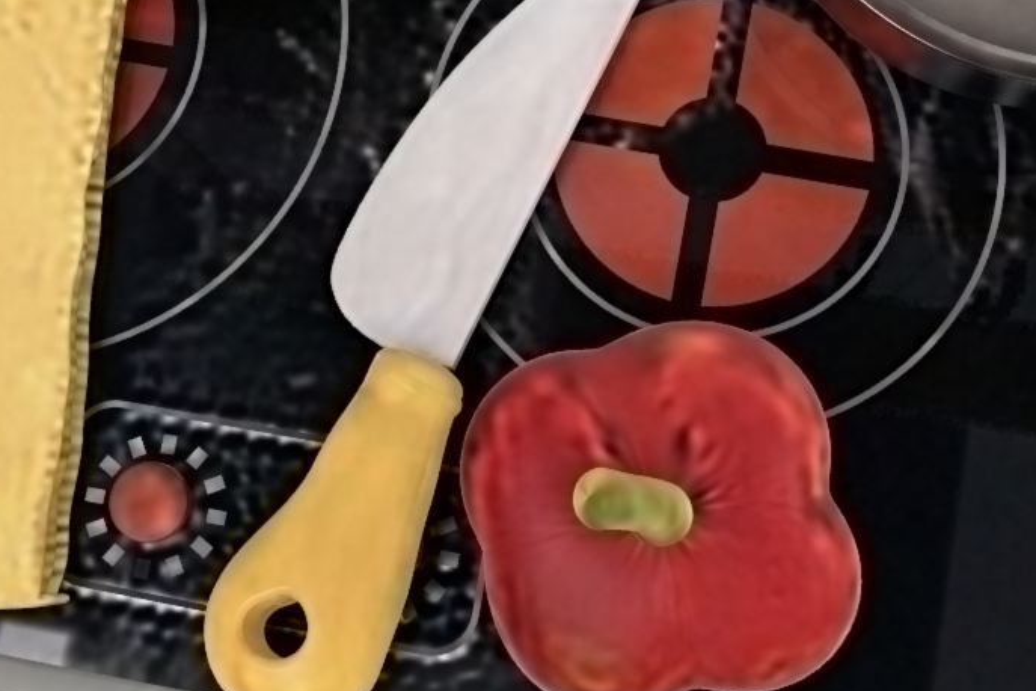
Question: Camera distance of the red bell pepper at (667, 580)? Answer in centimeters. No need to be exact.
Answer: approximately 17cm

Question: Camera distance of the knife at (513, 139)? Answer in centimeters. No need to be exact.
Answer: approximately 23cm

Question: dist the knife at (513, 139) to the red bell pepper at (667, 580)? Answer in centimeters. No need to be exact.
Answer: approximately 8cm

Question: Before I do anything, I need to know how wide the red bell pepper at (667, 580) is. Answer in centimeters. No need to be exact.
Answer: approximately 4cm

